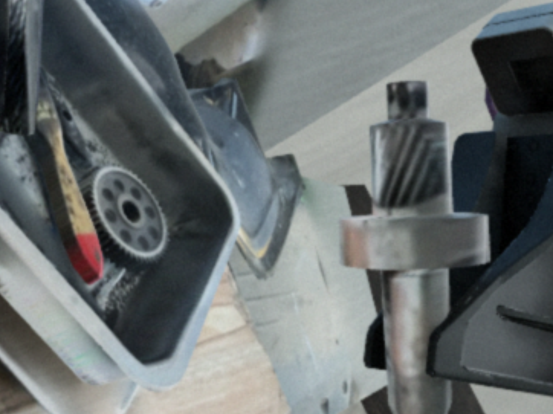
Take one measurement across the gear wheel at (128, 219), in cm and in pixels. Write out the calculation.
True span ~ 7.3 cm
Edge pixels: (108, 163), (146, 270)
Span in pixels = sqrt((146 - 108)**2 + (270 - 163)**2) = 114 px
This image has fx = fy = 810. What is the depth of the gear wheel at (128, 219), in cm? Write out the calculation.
Depth = focal length * true span / span in pixels = 810 * 7.3 / 114 = 51.9 cm
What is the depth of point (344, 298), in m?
1.18
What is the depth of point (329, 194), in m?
1.34
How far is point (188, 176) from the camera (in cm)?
55.7
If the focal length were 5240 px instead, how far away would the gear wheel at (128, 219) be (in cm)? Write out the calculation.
Depth = focal length * true span / span in pixels = 5240 * 7.3 / 114 = 335.5 cm
